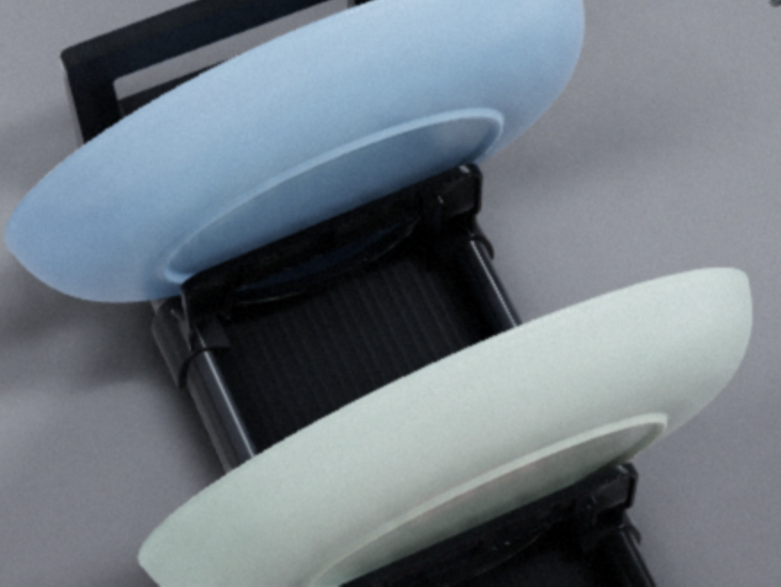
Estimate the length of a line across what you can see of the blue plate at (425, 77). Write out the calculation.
Actual span ≈ 18.8 cm
Edge pixels: (16, 257), (583, 12)
Span in the image = √((583 − 16)² + (257 − 12)²) = 618 px
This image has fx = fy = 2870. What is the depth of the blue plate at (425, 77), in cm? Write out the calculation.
Depth = focal length × actual span ÷ span in the image = 2870 × 18.8 ÷ 618 = 87.3 cm
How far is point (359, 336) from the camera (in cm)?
98.0
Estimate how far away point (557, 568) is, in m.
0.933
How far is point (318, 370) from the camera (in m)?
0.975
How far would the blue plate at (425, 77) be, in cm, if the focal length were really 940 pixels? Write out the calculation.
Depth = focal length × actual span ÷ span in the image = 940 × 18.8 ÷ 618 = 28.6 cm
